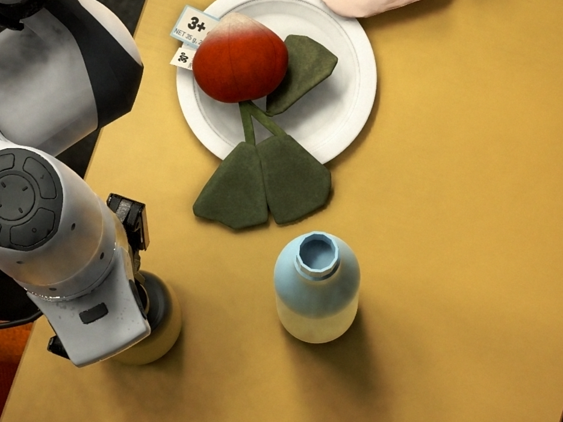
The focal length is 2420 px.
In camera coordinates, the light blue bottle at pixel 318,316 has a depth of 1.93 m.
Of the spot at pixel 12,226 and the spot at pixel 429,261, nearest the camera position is the spot at pixel 12,226.
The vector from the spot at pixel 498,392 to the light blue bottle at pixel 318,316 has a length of 0.23 m.
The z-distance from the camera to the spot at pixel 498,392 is 2.07 m.
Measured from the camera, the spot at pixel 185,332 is 2.08 m away.
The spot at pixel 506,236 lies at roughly 2.10 m from the camera.
